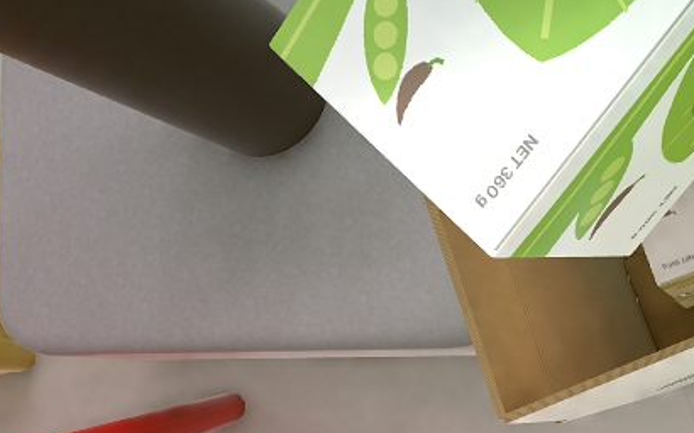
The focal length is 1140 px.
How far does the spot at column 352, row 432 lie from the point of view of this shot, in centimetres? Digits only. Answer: 124.6
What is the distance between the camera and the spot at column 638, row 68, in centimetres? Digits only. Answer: 21.1
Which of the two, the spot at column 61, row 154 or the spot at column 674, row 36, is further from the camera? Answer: spot at column 61, row 154
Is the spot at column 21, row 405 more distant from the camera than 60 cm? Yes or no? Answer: Yes.
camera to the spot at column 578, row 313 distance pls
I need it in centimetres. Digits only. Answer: 56.7
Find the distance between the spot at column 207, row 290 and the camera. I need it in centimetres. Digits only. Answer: 104.0
